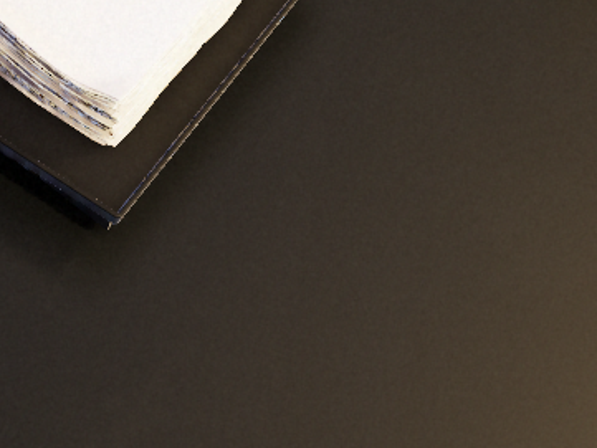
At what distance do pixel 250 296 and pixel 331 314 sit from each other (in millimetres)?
44

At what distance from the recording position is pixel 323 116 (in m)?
2.09

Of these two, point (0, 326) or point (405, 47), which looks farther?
point (405, 47)

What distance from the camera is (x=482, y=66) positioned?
6.969 feet

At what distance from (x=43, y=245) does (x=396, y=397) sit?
201mm

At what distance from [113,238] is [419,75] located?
0.20m

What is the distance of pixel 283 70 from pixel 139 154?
122mm

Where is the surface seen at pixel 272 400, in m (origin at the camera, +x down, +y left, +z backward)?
(0.092, 0.014, -2.000)

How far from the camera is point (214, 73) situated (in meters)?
2.05

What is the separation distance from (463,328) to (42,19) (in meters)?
0.28

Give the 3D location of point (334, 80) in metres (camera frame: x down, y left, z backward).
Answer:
(-0.079, -0.020, -2.103)

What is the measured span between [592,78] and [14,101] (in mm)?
333

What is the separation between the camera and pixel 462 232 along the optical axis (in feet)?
6.79

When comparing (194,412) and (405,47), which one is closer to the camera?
(194,412)

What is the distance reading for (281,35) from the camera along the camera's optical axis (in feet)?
6.92

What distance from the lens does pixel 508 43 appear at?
84.04 inches

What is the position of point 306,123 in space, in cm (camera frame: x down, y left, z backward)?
(-5.5, -0.4, -208.6)

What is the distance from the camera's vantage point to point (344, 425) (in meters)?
2.00

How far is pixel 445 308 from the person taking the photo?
204.5 centimetres

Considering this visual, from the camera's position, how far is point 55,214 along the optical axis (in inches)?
79.95
